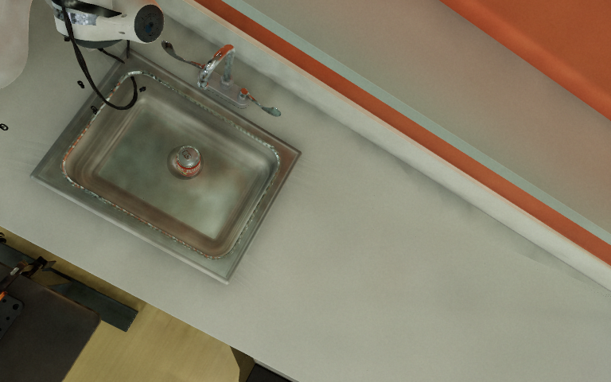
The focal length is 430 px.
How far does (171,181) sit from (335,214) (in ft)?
1.393

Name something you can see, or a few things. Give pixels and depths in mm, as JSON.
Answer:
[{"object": "red can", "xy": [184, 155], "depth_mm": 1003}, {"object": "faucet handle", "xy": [169, 47], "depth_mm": 930}, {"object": "faucet spout", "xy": [227, 74], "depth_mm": 952}]

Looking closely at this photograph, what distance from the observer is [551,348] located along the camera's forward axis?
1.156 m

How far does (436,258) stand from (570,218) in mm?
495

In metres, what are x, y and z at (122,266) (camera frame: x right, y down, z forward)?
(-0.397, 0.163, 0.924)

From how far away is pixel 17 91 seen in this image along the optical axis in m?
0.930

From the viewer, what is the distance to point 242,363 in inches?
43.37

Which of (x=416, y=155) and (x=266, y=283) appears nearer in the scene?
(x=266, y=283)

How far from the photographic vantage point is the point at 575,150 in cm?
64.6

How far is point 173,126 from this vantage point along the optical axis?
3.639ft

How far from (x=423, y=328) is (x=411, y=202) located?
0.319 meters

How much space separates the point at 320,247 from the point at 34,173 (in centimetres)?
65.1

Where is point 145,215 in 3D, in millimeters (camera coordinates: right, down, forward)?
(-390, 59, 1045)

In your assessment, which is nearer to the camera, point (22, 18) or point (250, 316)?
point (22, 18)

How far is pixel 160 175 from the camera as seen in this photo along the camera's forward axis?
1.082 m

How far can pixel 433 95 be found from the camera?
0.592m

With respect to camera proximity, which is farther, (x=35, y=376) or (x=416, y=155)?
(x=416, y=155)

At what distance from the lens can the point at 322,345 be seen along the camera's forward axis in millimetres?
1004
